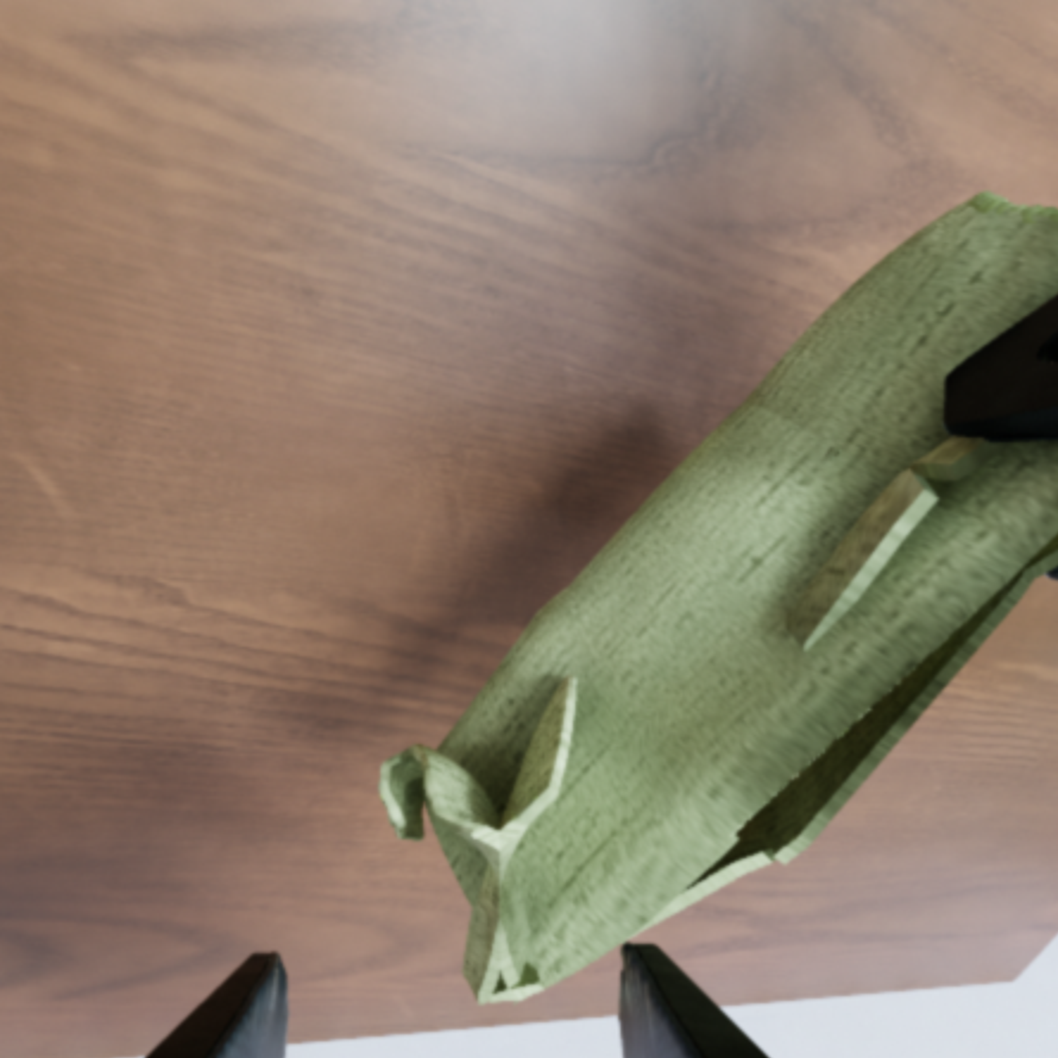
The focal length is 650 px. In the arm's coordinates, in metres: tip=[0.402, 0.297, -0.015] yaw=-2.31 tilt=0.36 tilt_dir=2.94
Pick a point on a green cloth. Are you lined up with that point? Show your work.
Green cloth: pixel (666, 655)
Spot straight below the gripper: (422, 765)
Error right in the picture ≈ 0.053 m
Error up in the picture ≈ 0.017 m
Picture right, in the arm's axes = (cos(yaw), sin(yaw)) = (cos(-2.31), sin(-2.31)) = (-0.674, -0.739)
Picture up, in the arm's axes = (-sin(yaw), cos(yaw)) = (0.739, -0.674)
Move = error right × picture right + error up × picture up = 0.053 × (-0.674, -0.739) + 0.017 × (0.739, -0.674) = (-0.023, -0.051) m
Goal = tip + move = (0.402, 0.297) + (-0.023, -0.051) = (0.379, 0.246) m
Length of the move = √((-0.023)² + (-0.051)²) = 0.056 m
Lined up (within 0.02 m)? 0.056 ≥ 0.02, so no
